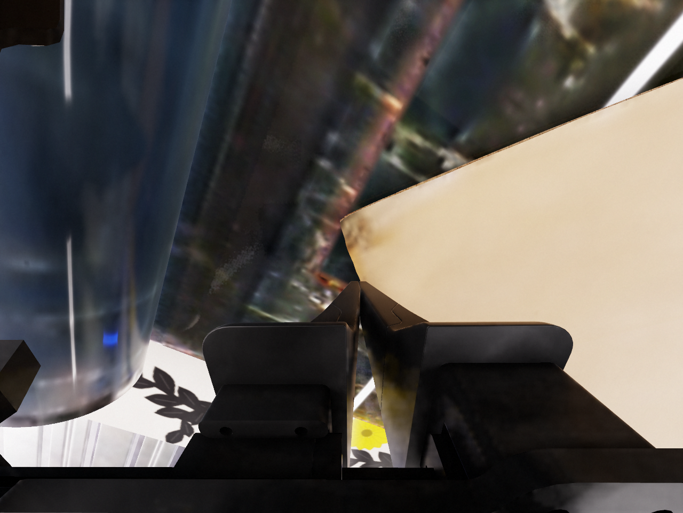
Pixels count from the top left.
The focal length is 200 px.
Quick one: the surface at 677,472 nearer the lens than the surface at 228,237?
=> yes
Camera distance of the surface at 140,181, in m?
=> 0.068 metres
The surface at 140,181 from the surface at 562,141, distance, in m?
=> 0.175 metres
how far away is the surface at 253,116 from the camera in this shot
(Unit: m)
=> 0.100 metres
